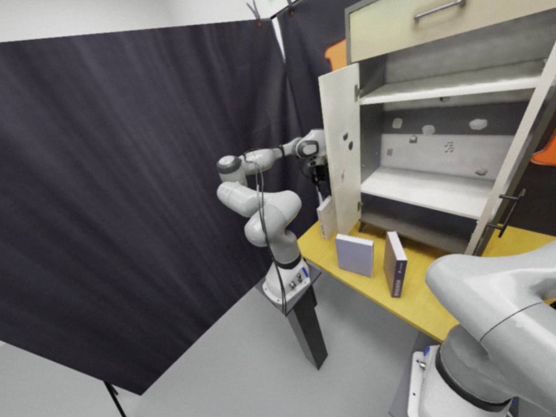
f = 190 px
the spot at (518,386) camera depth: 27.9 centimetres
lens-to-grey book at (359,249) distance: 88.9 centimetres
the dark book at (394,268) camera distance: 77.9 centimetres
the cabinet at (436,126) camera distance: 87.1 centimetres
the spot at (390,133) camera depth: 102.5 centimetres
the spot at (275,234) depth: 63.0 centimetres
closer one (the spot at (398,130), the spot at (427,409)): The spot at (427,409)
